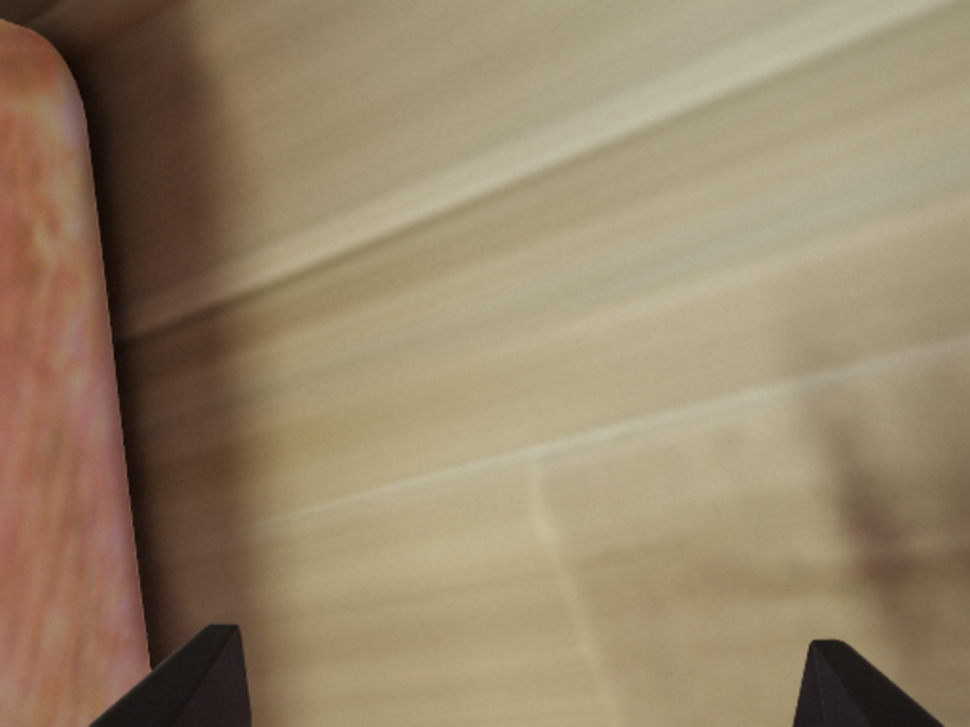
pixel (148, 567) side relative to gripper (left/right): left
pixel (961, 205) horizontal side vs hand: right
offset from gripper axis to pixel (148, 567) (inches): 4.1 left, then 5.2 down
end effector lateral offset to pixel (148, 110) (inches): 3.7 left
